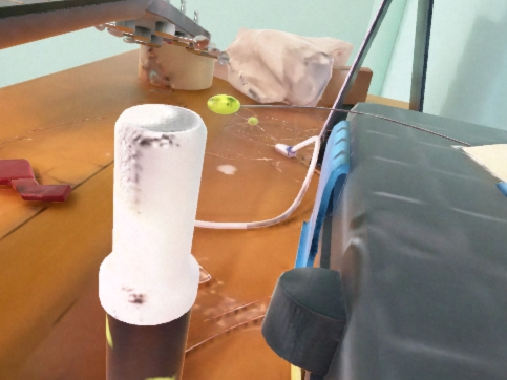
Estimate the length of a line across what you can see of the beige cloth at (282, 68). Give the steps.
True size ≈ 8.1 cm
Opposite edges: (278, 101), (287, 32)
Size in pixels = √((287 − 278)² + (101 − 32)²) = 70 px
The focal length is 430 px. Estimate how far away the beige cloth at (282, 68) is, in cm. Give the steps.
Depth = focal length × true size / size in pixels = 430 × 8.1 / 70 = 49.8 cm
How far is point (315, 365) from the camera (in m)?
0.07
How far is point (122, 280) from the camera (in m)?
0.10
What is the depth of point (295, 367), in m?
0.18
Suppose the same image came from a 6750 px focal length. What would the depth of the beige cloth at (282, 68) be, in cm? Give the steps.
Depth = focal length × true size / size in pixels = 6750 × 8.1 / 70 = 781.1 cm
